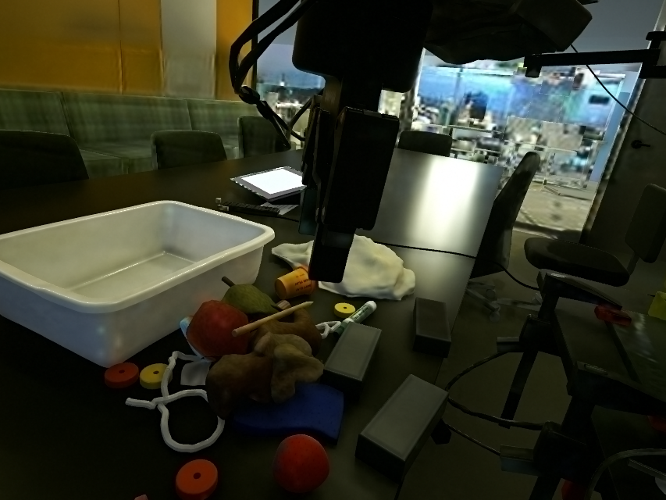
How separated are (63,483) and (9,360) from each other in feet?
0.698

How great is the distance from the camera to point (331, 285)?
0.752 m

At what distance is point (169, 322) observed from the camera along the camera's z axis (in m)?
0.538

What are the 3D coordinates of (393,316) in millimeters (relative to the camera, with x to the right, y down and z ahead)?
(103, 113, 688)

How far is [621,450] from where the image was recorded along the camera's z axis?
1.056ft

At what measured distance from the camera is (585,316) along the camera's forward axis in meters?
0.545

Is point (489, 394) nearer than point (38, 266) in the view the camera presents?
No

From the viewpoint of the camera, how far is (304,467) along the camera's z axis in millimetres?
341

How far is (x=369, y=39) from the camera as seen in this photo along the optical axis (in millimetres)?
206

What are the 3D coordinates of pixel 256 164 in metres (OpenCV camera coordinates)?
(-0.364, -0.406, 1.909)

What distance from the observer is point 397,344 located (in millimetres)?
608

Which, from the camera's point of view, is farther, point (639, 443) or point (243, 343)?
point (243, 343)

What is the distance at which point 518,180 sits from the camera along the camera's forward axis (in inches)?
71.62

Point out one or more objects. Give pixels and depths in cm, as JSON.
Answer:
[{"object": "dark grey block", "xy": [348, 359], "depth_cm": 50.5}, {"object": "white plastic tub", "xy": [87, 301], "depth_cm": 41.7}, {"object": "red ball", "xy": [293, 473], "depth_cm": 34.0}, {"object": "chair", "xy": [540, 262], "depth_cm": 200.0}]

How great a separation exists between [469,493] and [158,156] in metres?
1.629

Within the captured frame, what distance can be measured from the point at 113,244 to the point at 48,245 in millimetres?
110

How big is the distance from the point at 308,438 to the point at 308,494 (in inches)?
1.93

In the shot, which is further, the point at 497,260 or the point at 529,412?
the point at 497,260
